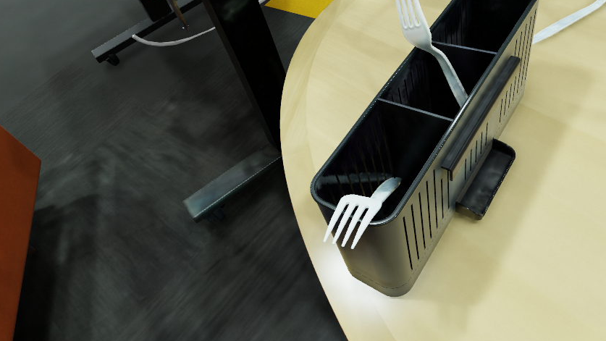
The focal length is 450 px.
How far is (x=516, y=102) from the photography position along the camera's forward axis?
421 mm

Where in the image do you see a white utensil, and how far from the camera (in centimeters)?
(374, 203), 27.6 centimeters

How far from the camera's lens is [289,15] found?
5.417 feet

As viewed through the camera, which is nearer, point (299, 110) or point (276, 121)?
point (299, 110)

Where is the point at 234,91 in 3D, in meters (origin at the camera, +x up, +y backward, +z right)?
(0.261, -1.455, -0.227)

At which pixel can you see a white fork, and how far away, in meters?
[417,31], 0.332 meters

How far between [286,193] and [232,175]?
146 mm

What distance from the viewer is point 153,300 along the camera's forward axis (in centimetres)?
104.8

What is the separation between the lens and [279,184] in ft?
3.821

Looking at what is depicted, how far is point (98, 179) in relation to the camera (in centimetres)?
136.2

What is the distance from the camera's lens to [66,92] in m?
1.730

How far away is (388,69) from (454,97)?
14.1 cm

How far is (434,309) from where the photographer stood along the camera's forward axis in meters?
0.337

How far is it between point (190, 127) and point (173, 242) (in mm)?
413

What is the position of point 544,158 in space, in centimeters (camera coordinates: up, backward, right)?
(1.1, -39.1, 21.0)

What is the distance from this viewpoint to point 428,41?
332mm

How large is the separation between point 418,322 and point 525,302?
0.076 meters

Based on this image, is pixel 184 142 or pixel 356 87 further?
pixel 184 142

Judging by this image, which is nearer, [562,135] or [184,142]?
[562,135]
